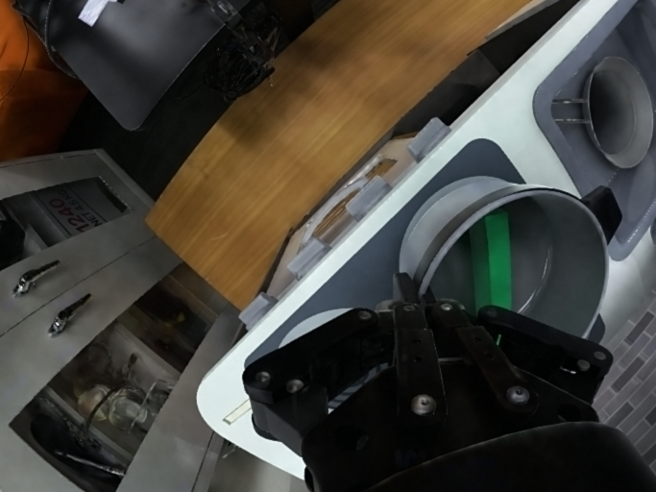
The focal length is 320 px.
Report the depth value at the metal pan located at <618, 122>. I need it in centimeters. It's roughly 23.8 centimetres from the lens.
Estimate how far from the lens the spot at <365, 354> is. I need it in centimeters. The spot at <365, 354> sits about 11.8 centimetres away.
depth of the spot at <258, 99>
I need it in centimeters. The camera is 66.6 centimetres from the spot at <258, 99>.
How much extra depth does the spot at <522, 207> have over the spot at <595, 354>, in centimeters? The spot at <522, 207> is farther by 10.5 centimetres.
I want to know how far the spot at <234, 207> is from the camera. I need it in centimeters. Around 74.1 centimetres.
